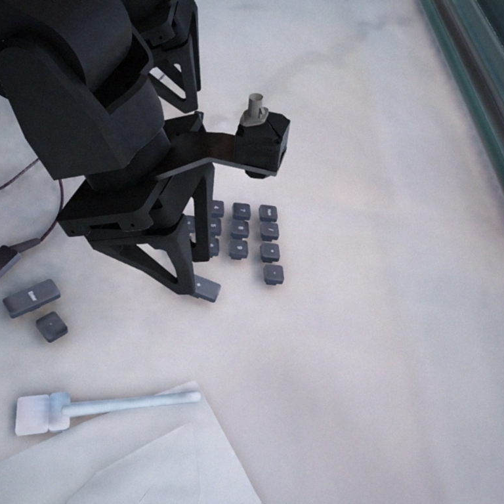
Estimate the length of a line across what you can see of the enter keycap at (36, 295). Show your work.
Real size ≈ 3.8 cm
Opposite edges: (6, 309), (57, 287)
Apparent size = √((57 - 6)² + (309 - 287)²) = 56 px
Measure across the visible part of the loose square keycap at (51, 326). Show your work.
Real size ≈ 1.9 cm
Opposite edges: (43, 316), (59, 337)
Apparent size = √((59 - 43)² + (337 - 316)²) = 26 px
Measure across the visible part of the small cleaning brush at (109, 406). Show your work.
Real size ≈ 11.6 cm
Opposite edges: (16, 416), (200, 398)
Apparent size = √((200 - 16)² + (416 - 398)²) = 185 px
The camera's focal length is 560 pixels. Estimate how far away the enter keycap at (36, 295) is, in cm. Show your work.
Depth = focal length · real size / apparent size = 560 · 3.8 / 56 = 38.0 cm
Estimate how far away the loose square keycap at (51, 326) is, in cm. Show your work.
Depth = focal length · real size / apparent size = 560 · 1.9 / 26 = 40.9 cm
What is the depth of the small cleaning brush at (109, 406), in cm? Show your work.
Depth = focal length · real size / apparent size = 560 · 11.6 / 185 = 35.1 cm
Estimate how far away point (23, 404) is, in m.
0.348
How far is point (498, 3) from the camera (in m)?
0.758
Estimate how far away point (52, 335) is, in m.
0.377
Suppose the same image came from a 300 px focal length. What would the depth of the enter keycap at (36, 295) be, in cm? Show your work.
Depth = focal length · real size / apparent size = 300 · 3.8 / 56 = 20.4 cm
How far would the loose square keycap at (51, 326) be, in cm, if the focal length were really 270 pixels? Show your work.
Depth = focal length · real size / apparent size = 270 · 1.9 / 26 = 19.7 cm
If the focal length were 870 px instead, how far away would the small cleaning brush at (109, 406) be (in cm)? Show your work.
Depth = focal length · real size / apparent size = 870 · 11.6 / 185 = 54.6 cm
